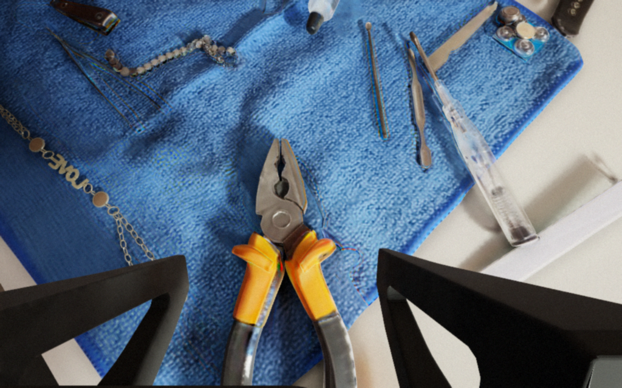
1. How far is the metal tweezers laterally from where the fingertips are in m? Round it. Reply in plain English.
It comes to 0.12 m left.
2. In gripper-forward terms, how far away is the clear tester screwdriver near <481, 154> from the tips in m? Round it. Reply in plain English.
0.06 m in the pointing direction.
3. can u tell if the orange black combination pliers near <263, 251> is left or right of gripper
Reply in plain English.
Left for the orange black combination pliers.
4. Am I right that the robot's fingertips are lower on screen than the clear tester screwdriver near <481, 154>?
Yes.
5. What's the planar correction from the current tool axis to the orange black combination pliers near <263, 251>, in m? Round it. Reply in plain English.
Go 0.01 m left and 0.01 m down.
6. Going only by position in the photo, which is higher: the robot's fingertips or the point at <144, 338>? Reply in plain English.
The robot's fingertips are higher in the photo.
